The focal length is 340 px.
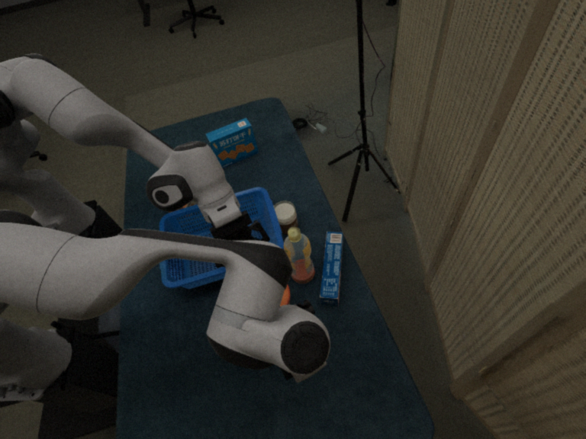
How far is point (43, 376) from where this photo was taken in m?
0.862

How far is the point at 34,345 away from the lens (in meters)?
0.834

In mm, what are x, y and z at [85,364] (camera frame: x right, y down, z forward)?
(-601, 422, 978)

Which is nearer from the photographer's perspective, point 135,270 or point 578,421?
point 135,270

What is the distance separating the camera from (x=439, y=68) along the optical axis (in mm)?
1271

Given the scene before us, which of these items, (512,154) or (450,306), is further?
(450,306)

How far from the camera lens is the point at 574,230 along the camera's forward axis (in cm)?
64.6

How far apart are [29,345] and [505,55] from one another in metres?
1.370

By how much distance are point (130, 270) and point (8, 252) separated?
5.41 inches

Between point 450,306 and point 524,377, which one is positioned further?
point 450,306

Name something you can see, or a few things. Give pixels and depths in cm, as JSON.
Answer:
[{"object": "blue box", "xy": [231, 150], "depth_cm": 126.9}, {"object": "black stand", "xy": [362, 111], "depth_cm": 164.0}]

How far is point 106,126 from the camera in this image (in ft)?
2.342

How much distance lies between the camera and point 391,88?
1.894 meters

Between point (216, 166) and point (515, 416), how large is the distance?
118.7 centimetres

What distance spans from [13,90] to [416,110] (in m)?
1.480

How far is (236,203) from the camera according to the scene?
74.8 cm

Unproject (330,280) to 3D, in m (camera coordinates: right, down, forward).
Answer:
(0.103, 0.167, 0.917)

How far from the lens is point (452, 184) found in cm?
124.8
